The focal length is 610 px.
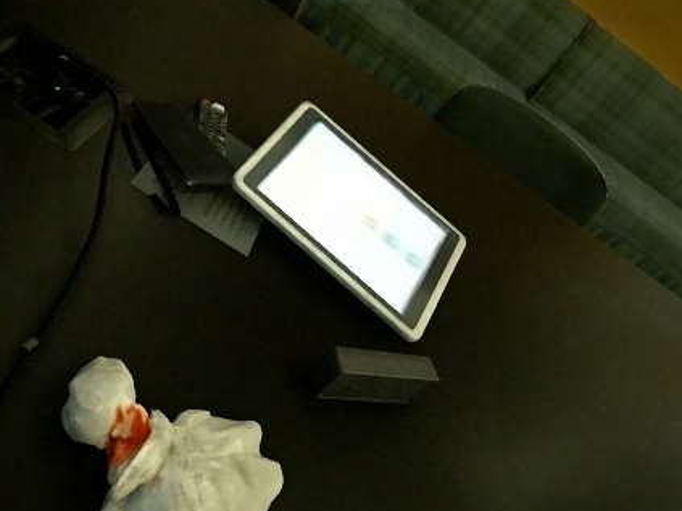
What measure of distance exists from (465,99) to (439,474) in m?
0.936

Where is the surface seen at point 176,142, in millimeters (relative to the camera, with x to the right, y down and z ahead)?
(-182, -125, 658)

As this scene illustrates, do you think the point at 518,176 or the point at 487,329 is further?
the point at 518,176

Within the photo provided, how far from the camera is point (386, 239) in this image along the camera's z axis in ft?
2.367

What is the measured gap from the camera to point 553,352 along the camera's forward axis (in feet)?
3.003

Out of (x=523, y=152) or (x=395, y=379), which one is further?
(x=523, y=152)

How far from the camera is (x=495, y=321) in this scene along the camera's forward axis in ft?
2.863

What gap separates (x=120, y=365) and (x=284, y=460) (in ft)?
0.544

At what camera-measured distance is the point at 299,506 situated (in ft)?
1.616

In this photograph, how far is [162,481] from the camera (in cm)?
37.7

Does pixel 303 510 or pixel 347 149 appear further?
pixel 347 149

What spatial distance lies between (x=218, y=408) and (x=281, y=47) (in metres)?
0.725

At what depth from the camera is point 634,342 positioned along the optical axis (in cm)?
110.9

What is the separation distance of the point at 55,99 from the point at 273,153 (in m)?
0.255

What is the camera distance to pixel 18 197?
510 mm

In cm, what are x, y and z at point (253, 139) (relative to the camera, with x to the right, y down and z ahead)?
(-11.6, -15.5, 80.1)

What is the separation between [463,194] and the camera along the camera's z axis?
3.580 ft

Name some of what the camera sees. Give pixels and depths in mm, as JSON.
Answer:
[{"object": "white plush toy", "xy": [166, 497], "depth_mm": 365}, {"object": "tablet", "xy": [328, 179], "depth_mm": 720}, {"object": "rectangular block", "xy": [390, 381], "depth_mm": 593}]
